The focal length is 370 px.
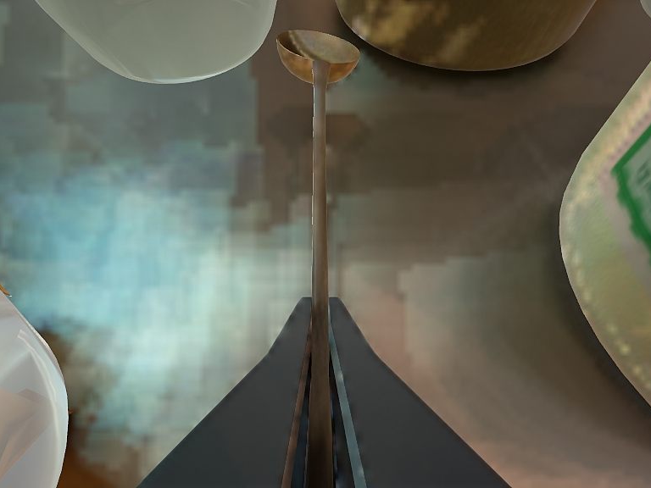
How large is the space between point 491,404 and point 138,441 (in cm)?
11.8

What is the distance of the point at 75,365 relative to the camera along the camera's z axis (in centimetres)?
13.1

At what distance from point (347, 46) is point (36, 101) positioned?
0.175 m

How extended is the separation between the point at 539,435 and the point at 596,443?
0.018 meters

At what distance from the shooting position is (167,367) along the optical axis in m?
0.132

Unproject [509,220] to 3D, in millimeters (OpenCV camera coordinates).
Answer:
(81, -10, 168)

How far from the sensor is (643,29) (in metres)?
0.246

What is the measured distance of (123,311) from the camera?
5.58 inches

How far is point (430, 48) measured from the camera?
0.208 meters

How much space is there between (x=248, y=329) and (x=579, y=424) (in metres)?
0.116

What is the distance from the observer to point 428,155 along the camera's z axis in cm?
18.7

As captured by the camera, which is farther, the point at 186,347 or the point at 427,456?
the point at 186,347

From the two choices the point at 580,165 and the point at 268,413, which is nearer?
the point at 268,413

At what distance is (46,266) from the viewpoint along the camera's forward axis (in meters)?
0.151

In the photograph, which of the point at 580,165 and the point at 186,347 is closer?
the point at 186,347

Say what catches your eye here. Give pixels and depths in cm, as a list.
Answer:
- long metal ladle (331, 61): 17.3 cm

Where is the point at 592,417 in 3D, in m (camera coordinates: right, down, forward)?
(0.088, 0.057, 0.128)

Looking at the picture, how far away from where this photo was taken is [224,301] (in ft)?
0.476
